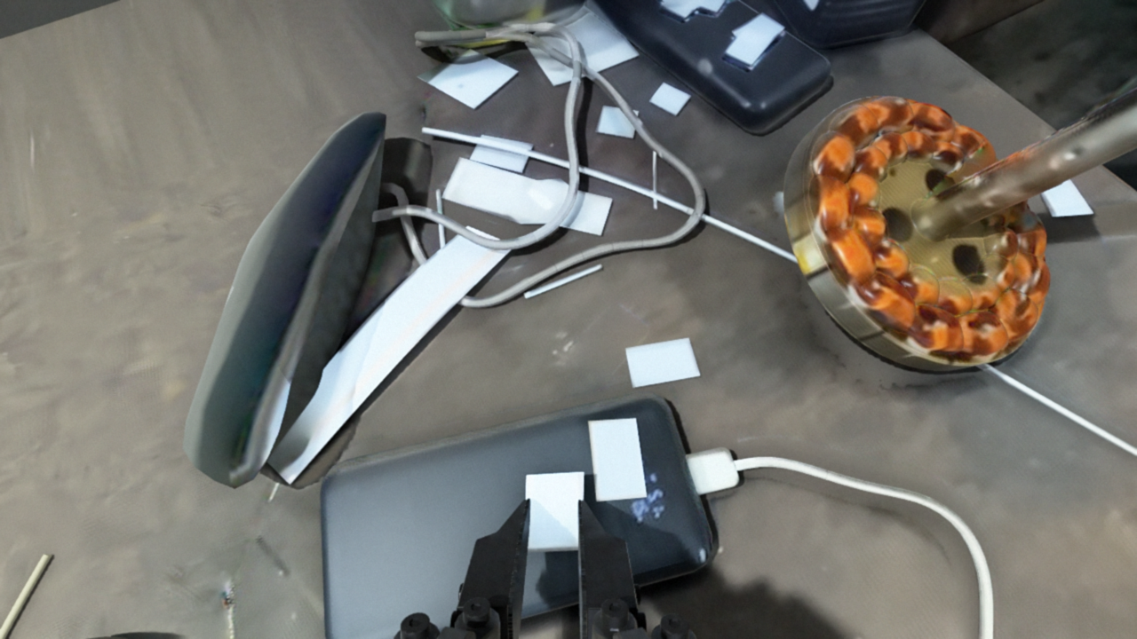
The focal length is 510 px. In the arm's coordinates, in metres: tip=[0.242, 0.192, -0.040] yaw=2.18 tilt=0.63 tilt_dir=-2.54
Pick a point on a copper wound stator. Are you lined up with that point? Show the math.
Copper wound stator: at (974, 285)
Where the gripper would land if lowered vertically: (555, 506)
Error right in the image ≈ 0.176 m
Error up in the image ≈ 0.086 m
Image right, in the arm's axes = (cos(yaw), sin(yaw)) = (cos(2.18), sin(2.18)) = (-0.572, 0.820)
Image up, in the arm's axes = (-sin(yaw), cos(yaw)) = (-0.820, -0.572)
Move = error right × image right + error up × image up = 0.176 × (-0.572, 0.820) + 0.086 × (-0.820, -0.572) = (-0.171, 0.095) m
Target = tip + move = (0.242, 0.192) + (-0.171, 0.095) = (0.071, 0.287) m
Length of the move = √((-0.171)² + 0.095²) = 0.196 m
Lined up (within 0.02 m)? 0.196 ≥ 0.02, so no
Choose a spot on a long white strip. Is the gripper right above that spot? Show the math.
Long white strip: at (450, 280)
Where the gripper would land if lowered vertically: (555, 506)
Error right in the image ≈ -0.050 m
Error up in the image ≈ 0.102 m
Image right, in the arm's axes = (cos(yaw), sin(yaw)) = (cos(2.18), sin(2.18)) = (-0.572, 0.820)
Image up, in the arm's axes = (-sin(yaw), cos(yaw)) = (-0.820, -0.572)
Move = error right × image right + error up × image up = -0.050 × (-0.572, 0.820) + 0.102 × (-0.820, -0.572) = (-0.055, -0.099) m
Target = tip + move = (0.242, 0.192) + (-0.055, -0.099) = (0.187, 0.093) m
Length of the move = √((-0.055)² + (-0.099)²) = 0.113 m
Lined up (within 0.02 m)? 0.113 ≥ 0.02, so no
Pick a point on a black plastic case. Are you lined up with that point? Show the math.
Black plastic case: at (776, 82)
Where the gripper would land if lowered vertically: (555, 506)
Error right in the image ≈ 0.121 m
Error up in the image ≈ 0.218 m
Image right, in the arm's axes = (cos(yaw), sin(yaw)) = (cos(2.18), sin(2.18)) = (-0.572, 0.820)
Image up, in the arm's axes = (-sin(yaw), cos(yaw)) = (-0.820, -0.572)
Move = error right × image right + error up × image up = 0.121 × (-0.572, 0.820) + 0.218 × (-0.820, -0.572) = (-0.248, -0.025) m
Target = tip + move = (0.242, 0.192) + (-0.248, -0.025) = (-0.006, 0.167) m
Length of the move = √((-0.248)² + (-0.025)²) = 0.249 m
Lined up (within 0.02 m)? 0.249 ≥ 0.02, so no
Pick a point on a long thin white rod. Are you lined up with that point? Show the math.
Long thin white rod: at (1044, 401)
Where the gripper would land if lowered vertically: (555, 506)
Error right in the image ≈ 0.211 m
Error up in the image ≈ 0.043 m
Image right, in the arm's axes = (cos(yaw), sin(yaw)) = (cos(2.18), sin(2.18)) = (-0.572, 0.820)
Image up, in the arm's axes = (-sin(yaw), cos(yaw)) = (-0.820, -0.572)
Move = error right × image right + error up × image up = 0.211 × (-0.572, 0.820) + 0.043 × (-0.820, -0.572) = (-0.156, 0.148) m
Target = tip + move = (0.242, 0.192) + (-0.156, 0.148) = (0.086, 0.340) m
Length of the move = √((-0.156)² + 0.148²) = 0.215 m
Lined up (within 0.02 m)? 0.215 ≥ 0.02, so no
